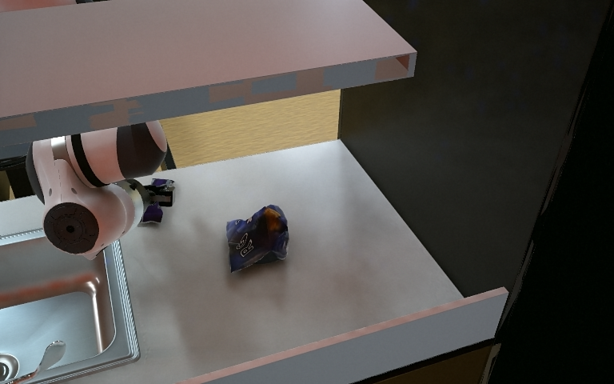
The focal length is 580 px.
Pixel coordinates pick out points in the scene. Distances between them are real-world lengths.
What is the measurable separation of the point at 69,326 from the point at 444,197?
27.49 inches

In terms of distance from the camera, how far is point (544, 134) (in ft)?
2.358

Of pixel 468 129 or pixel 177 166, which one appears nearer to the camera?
pixel 468 129

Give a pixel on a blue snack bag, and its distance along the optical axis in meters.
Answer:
(258, 248), 1.010 meters

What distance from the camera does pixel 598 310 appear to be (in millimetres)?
988

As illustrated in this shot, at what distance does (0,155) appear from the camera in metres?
1.242

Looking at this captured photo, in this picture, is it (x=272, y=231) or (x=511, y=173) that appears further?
(x=272, y=231)

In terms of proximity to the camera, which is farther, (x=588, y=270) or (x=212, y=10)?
(x=588, y=270)

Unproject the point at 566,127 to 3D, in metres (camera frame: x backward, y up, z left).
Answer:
(-0.682, 0.075, -0.304)

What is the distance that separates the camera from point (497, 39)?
2.512 feet

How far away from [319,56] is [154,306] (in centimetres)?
57.6

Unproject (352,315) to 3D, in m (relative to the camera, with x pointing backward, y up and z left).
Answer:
(-0.935, -0.199, -0.073)

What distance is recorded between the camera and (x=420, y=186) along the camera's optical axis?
1042 mm

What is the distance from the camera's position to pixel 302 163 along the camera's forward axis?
1.275 meters

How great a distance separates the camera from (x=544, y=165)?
2.390 ft

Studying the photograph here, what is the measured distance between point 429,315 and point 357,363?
12.1cm

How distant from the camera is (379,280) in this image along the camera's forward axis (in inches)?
39.32

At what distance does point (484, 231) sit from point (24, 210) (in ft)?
2.796
